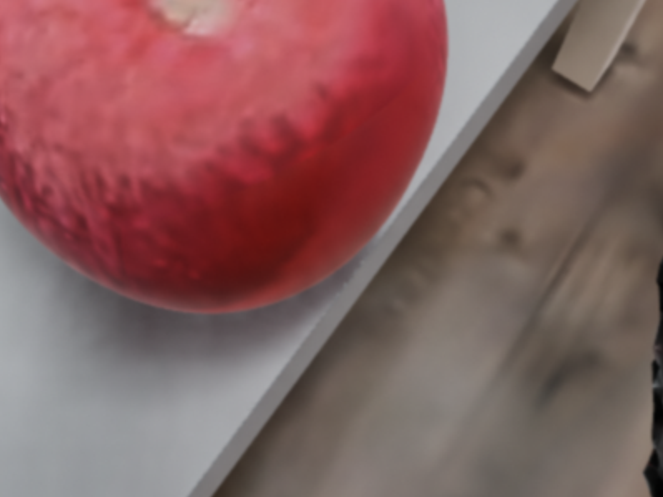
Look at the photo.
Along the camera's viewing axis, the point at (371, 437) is 89 centimetres out.
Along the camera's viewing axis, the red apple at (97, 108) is 12 centimetres out.
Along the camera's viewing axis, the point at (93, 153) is 12 centimetres out.
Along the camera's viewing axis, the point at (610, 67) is 104 centimetres out.
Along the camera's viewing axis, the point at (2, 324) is 17 centimetres out.
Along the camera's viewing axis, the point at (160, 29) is 13 centimetres out.
